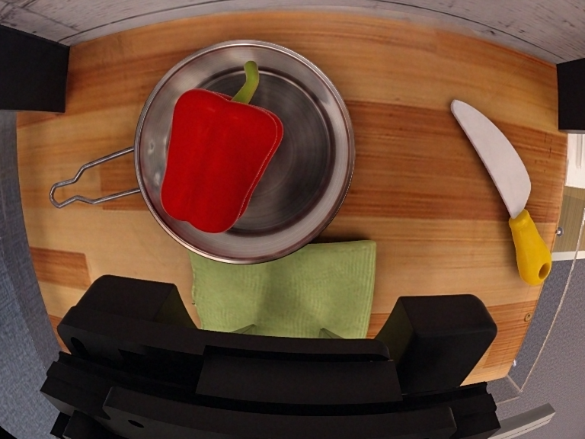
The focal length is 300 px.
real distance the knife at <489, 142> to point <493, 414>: 147 mm
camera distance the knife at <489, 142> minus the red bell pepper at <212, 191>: 26 mm
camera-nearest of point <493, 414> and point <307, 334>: point <493, 414>
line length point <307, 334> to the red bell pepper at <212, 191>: 98 mm
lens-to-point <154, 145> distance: 131 mm
